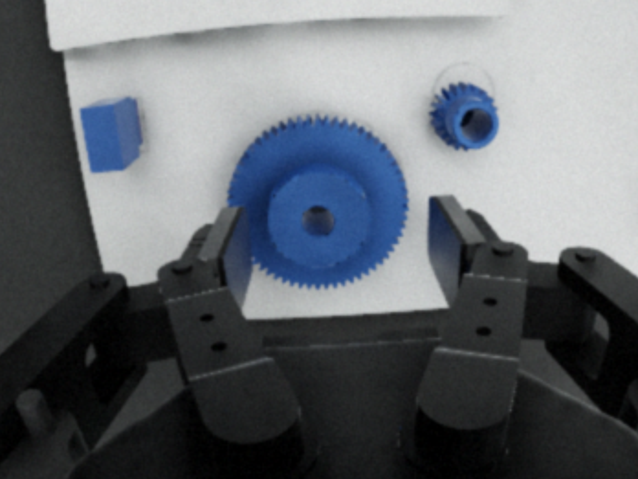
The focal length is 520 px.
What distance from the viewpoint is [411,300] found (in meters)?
0.203

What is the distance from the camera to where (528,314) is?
0.358 ft

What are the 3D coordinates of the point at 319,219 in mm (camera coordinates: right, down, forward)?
(0, -7, 182)

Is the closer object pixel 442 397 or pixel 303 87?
pixel 442 397

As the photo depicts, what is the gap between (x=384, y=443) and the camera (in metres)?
0.066

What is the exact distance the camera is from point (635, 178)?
0.597ft

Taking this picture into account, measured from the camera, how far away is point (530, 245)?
0.193 metres

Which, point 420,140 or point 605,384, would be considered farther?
point 420,140

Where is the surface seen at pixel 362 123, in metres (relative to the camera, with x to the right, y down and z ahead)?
(0.015, -0.039, 0.174)

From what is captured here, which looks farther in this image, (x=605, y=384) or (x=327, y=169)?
(x=327, y=169)

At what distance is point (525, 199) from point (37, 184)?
19.2 cm

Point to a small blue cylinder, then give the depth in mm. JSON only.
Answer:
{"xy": [466, 98], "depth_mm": 156}

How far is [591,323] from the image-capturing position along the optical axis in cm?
10.6

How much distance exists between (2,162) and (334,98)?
0.137 metres

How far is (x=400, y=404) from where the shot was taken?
0.072m

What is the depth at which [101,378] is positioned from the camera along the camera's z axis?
108 millimetres

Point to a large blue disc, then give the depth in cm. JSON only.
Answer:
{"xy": [279, 191], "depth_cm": 16.2}

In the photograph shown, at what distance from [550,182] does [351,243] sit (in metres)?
0.081

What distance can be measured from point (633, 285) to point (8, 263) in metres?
0.231
